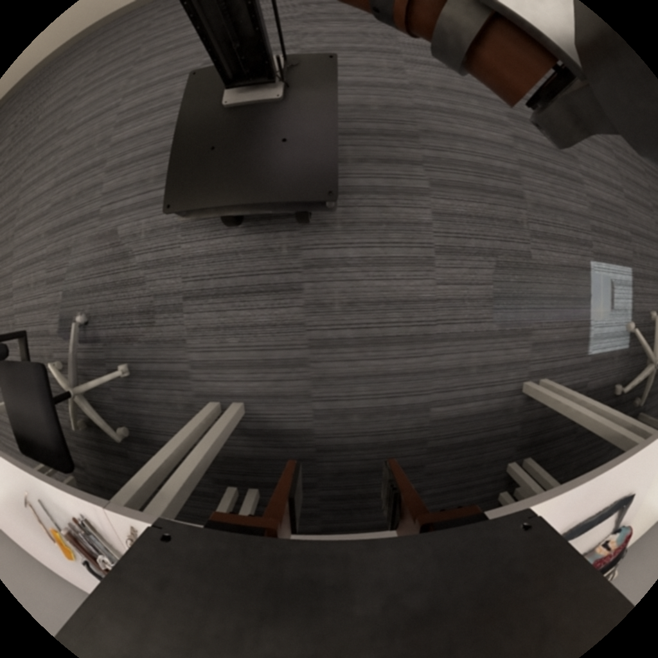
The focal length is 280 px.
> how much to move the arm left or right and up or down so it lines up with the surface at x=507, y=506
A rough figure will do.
right: 30 centimeters, then down: 22 centimeters
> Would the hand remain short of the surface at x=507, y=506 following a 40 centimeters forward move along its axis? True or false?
false
